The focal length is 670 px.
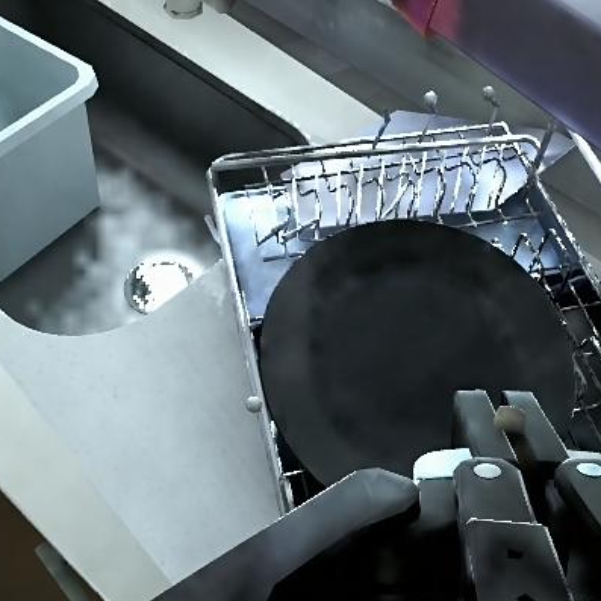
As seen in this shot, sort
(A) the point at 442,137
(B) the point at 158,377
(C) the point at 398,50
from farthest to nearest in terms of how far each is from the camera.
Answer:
(C) the point at 398,50 > (A) the point at 442,137 > (B) the point at 158,377

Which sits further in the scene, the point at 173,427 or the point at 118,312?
the point at 118,312

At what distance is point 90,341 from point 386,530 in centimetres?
59.1

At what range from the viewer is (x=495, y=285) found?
506 mm

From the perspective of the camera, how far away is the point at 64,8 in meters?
1.085

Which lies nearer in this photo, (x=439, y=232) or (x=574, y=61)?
(x=574, y=61)

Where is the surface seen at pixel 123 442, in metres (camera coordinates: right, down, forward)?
(-0.153, 0.125, 0.589)

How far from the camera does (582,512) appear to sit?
0.101 meters

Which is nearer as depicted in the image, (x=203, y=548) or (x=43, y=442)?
(x=203, y=548)

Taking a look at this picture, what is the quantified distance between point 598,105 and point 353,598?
0.376 ft

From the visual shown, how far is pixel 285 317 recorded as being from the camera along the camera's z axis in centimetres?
47.5

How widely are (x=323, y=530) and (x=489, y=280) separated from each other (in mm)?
436

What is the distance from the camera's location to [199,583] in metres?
0.087

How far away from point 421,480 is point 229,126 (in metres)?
0.878

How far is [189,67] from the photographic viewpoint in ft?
3.080

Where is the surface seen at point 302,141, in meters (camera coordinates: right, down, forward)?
(0.004, -0.193, 0.850)

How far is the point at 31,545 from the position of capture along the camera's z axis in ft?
4.701

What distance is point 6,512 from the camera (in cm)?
147.8

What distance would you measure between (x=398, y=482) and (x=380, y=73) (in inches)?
33.29

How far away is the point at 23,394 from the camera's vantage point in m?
0.619

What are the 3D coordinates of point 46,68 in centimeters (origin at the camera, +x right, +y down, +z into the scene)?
(-33.6, -30.4, 95.6)

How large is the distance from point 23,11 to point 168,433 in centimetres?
88.5

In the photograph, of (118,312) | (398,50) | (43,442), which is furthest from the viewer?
(118,312)
